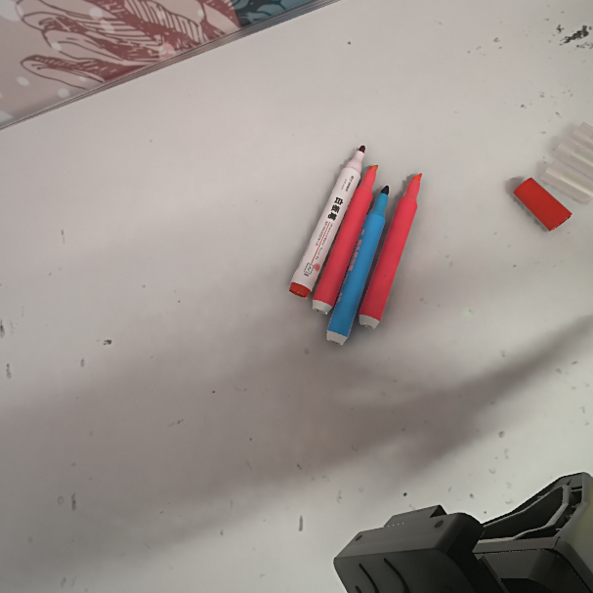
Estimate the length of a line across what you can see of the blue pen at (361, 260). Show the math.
True size ≈ 12.4 cm
Endpoints: (334, 342), (386, 185)
Apparent size = √((386 - 334)² + (342 - 185)²) = 165 px
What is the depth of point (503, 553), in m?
0.104
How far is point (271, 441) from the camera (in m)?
0.239
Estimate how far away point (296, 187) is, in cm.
29.4
